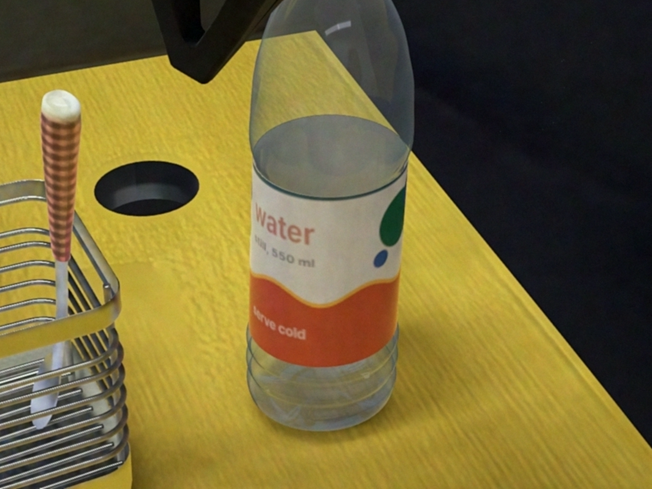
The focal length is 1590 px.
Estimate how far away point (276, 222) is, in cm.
62.8
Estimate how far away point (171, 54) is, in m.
0.510
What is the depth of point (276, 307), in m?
0.647
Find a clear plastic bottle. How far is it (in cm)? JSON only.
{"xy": [355, 120], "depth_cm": 59.8}
